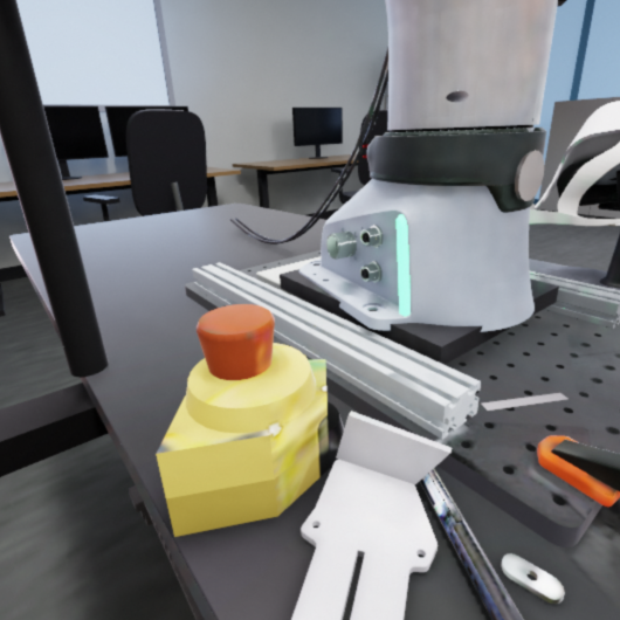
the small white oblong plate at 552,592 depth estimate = 17.2 cm
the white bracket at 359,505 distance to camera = 21.3 cm
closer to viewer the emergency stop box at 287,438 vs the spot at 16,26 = The emergency stop box at 287,438
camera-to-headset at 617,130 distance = 42.8 cm
